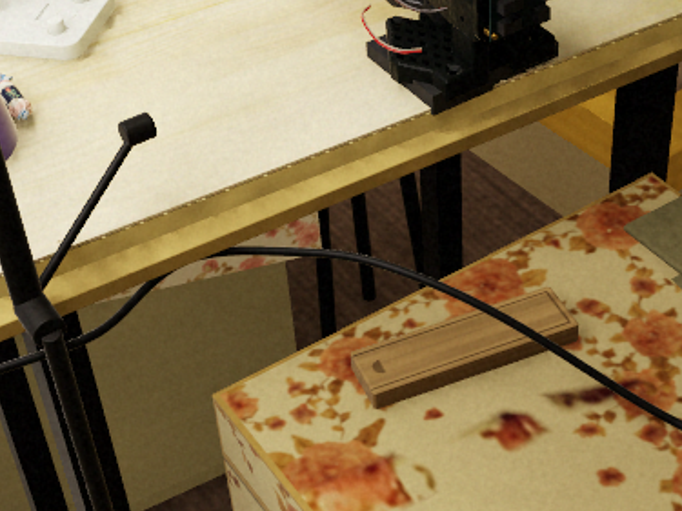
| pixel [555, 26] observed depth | 95 cm. |
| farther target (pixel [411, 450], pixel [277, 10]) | Pixel [277, 10]. |
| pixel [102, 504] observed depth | 89 cm. |
